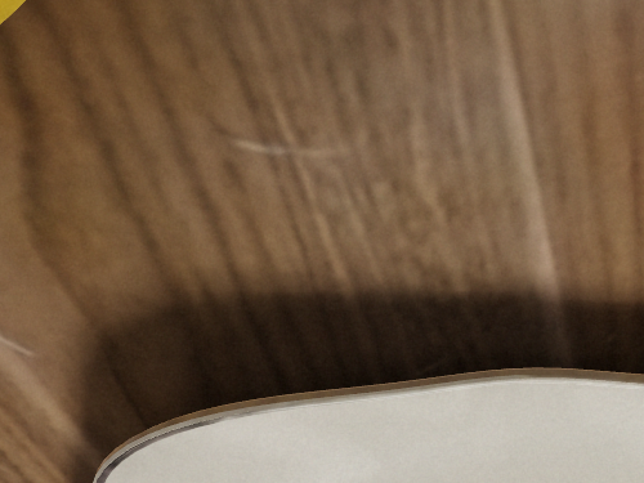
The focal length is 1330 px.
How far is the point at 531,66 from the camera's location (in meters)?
0.202

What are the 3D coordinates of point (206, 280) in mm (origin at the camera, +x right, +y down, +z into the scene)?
(-21, 7, 245)

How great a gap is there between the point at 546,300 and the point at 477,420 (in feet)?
0.098

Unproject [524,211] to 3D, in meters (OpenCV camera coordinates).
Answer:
(0.035, -0.005, 0.229)

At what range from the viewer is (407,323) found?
25.6 cm

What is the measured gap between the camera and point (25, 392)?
27.5 cm

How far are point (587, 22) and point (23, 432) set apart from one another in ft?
0.513

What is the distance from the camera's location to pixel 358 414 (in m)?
0.247

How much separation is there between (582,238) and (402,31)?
60 mm

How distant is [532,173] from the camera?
0.221m

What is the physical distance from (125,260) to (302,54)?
2.35 inches

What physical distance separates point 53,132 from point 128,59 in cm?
2.1

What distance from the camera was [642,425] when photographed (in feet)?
0.876

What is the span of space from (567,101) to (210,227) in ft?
0.214

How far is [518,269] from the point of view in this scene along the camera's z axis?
24.2 cm

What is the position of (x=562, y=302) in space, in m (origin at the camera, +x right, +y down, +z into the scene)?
(0.045, 0.011, 0.250)

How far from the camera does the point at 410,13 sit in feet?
0.638

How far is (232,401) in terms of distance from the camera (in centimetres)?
27.8
